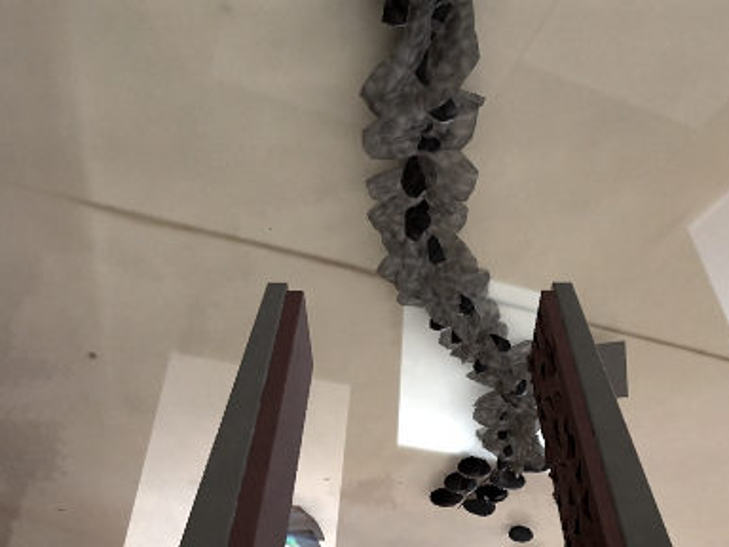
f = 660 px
Input: Of the surface at (652, 344) and the surface at (705, 261), is the latter farther from the camera? True or false?
Output: False
Input: The surface at (291, 451) is how far from the camera in inches? Tell me briefly.
Output: It's roughly 4.1 inches from the lens.
Input: is the surface at (412, 487) closer than 20 inches to the camera
True or false?
Output: True
Input: What depth does the camera see the surface at (312, 204) at in inches? Tell me briefly.
Output: 7.1 inches from the camera.
Input: Is the camera more than 4.3 inches away from the surface at (249, 325)? True or false?
Output: True
Input: distance from camera to the surface at (93, 430) in inches? Tell me briefly.
Output: I'd estimate 12.1 inches.
Input: How far apart, point to point, are the surface at (291, 451) and the surface at (249, 325) in inches? Tell me briefly.
Output: About 5.1 inches apart.
